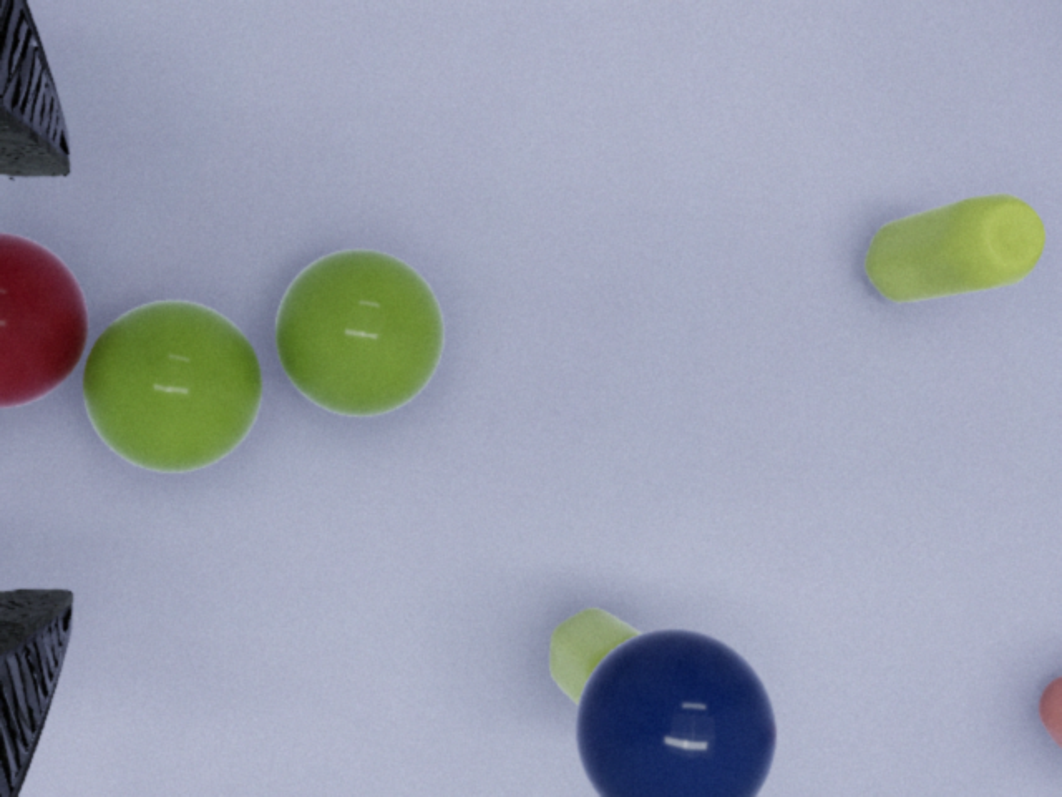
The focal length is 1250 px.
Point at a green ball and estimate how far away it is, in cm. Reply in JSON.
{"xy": [145, 376], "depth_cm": 23.5}
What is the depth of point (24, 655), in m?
0.16
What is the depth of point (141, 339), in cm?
23.8
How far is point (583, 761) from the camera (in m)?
0.21
